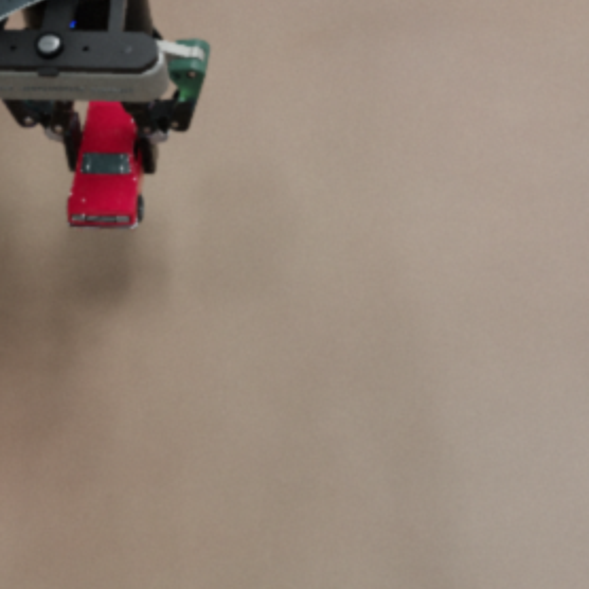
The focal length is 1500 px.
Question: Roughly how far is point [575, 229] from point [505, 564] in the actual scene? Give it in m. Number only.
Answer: 0.259

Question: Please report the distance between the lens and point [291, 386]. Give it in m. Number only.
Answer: 0.955

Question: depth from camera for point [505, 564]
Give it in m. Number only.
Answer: 0.871

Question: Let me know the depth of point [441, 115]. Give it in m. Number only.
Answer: 1.095

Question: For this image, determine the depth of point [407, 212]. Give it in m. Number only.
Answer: 1.039

